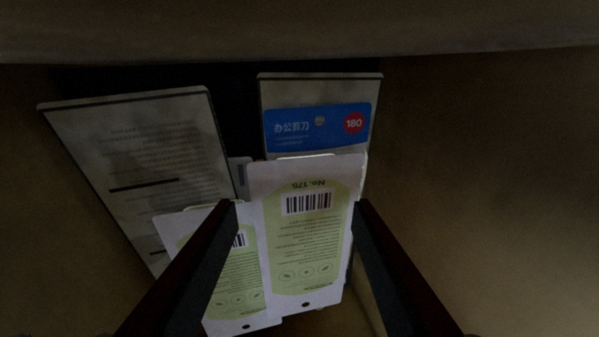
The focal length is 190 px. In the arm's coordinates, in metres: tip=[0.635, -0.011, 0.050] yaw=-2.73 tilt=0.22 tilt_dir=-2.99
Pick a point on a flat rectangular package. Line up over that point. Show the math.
Flat rectangular package: at (307, 271)
Spot straight below the gripper: (287, 184)
Offset right in the image ≈ 0.016 m
Offset up in the image ≈ -0.099 m
Image right, in the arm's axes = (cos(yaw), sin(yaw)) = (cos(-2.73), sin(-2.73)) = (-0.916, -0.400)
Image up, in the arm's axes = (-sin(yaw), cos(yaw)) = (0.400, -0.916)
Move = offset right × image right + offset up × image up = 0.016 × (-0.916, -0.400) + (-0.099) × (0.400, -0.916) = (-0.054, 0.084) m
Target = tip + move = (0.635, -0.011) + (-0.054, 0.084) = (0.581, 0.073) m
Distance to move = √((-0.054)² + 0.084²) = 0.100 m
Lined up before the move (within 0.02 m)? 0.100 ≥ 0.02, so no
